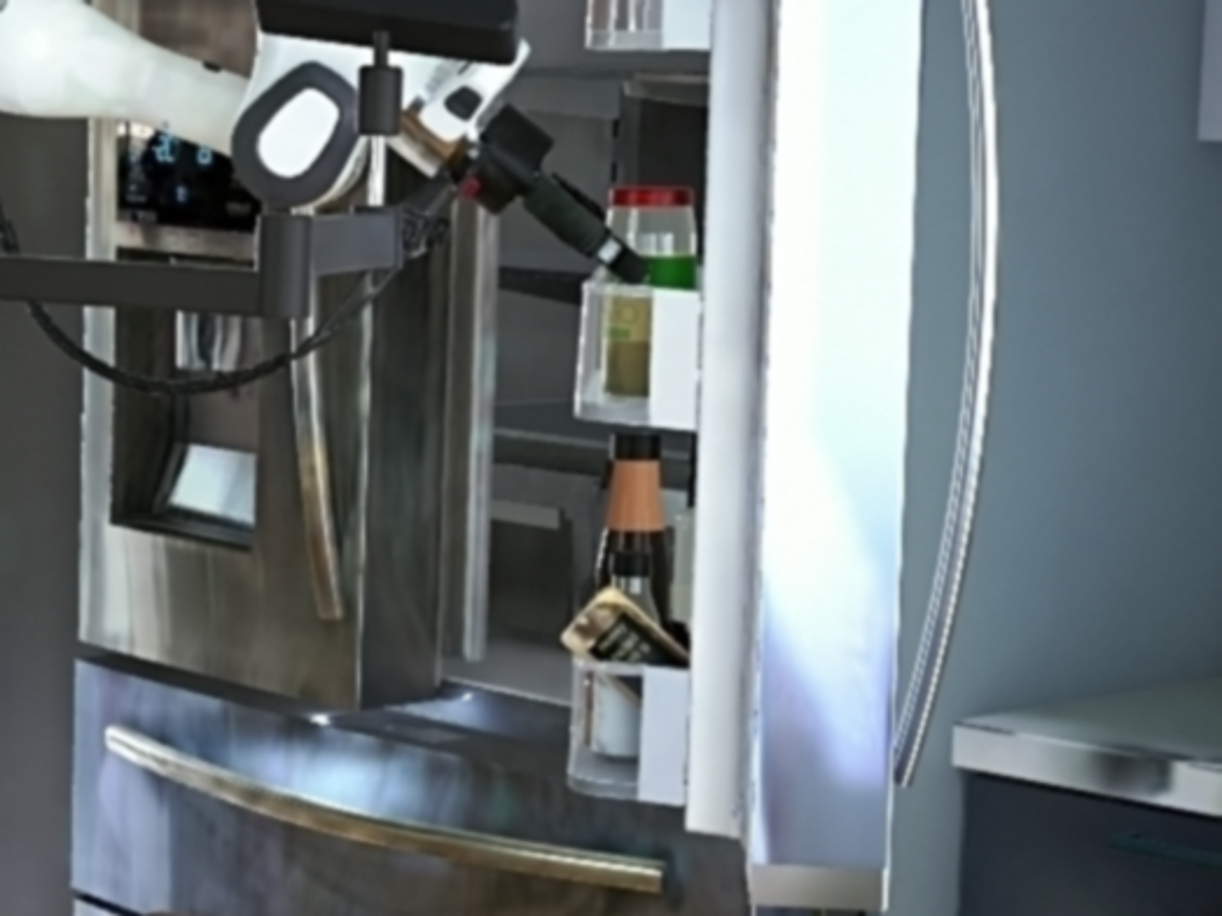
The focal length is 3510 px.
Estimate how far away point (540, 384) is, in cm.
391.0
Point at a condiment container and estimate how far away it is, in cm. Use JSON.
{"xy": [625, 629], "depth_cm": 256.5}
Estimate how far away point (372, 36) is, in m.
2.30
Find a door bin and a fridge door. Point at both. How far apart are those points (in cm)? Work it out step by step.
Door bin: pixel (636, 702), depth ≈ 255.9 cm
Fridge door: pixel (851, 230), depth ≈ 244.3 cm
Gap in the image plane ≈ 36.2 cm
Depth gap = 255.9 − 244.3 = 11.6 cm
Distance = √(gap in the image plane² + depth gap²) = √(36.2² + 11.6²) = 38.0 cm
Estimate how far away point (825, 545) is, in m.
2.47
